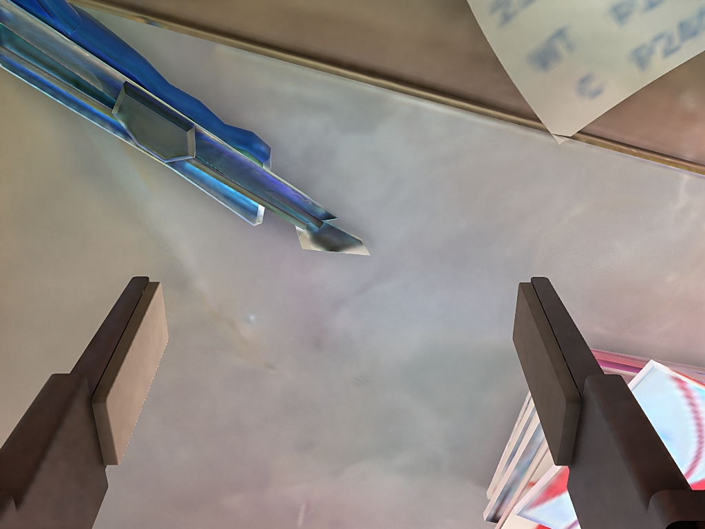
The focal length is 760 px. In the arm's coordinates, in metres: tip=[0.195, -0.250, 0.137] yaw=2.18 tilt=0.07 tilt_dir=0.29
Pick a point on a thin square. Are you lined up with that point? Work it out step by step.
Thin square: at (520, 459)
Spot straight below the gripper: (351, 133)
Gap right in the picture ≈ 0.079 m
Gap up in the picture ≈ -0.151 m
Picture right, in the arm's axes = (cos(yaw), sin(yaw)) = (cos(2.18), sin(2.18)) = (-0.572, 0.820)
Picture up, in the arm's axes = (-sin(yaw), cos(yaw)) = (-0.820, -0.572)
Move = gap right * picture right + gap up * picture up = 0.079 * (-0.572, 0.820) + (-0.151) * (-0.820, -0.572) = (0.079, 0.151) m
New position = tip + move = (0.195, -0.250) + (0.079, 0.151) = (0.274, -0.099) m
Length of the move = sqrt(0.079^2 + 0.151^2) = 0.170 m
Lined up (within 0.02 m)? 0.170 >= 0.02, so no
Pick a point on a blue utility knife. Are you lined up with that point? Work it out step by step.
Blue utility knife: at (127, 105)
Spot straight below the gripper: (351, 133)
Gap right in the picture ≈ -0.079 m
Gap up in the picture ≈ 0.019 m
Picture right, in the arm's axes = (cos(yaw), sin(yaw)) = (cos(2.18), sin(2.18)) = (-0.572, 0.820)
Picture up, in the arm's axes = (-sin(yaw), cos(yaw)) = (-0.820, -0.572)
Move = gap right * picture right + gap up * picture up = -0.079 * (-0.572, 0.820) + 0.019 * (-0.820, -0.572) = (0.030, -0.076) m
New position = tip + move = (0.195, -0.250) + (0.030, -0.076) = (0.225, -0.326) m
Length of the move = sqrt(0.030^2 + (-0.076)^2) = 0.082 m
Lined up (within 0.02 m)? 0.082 >= 0.02, so no
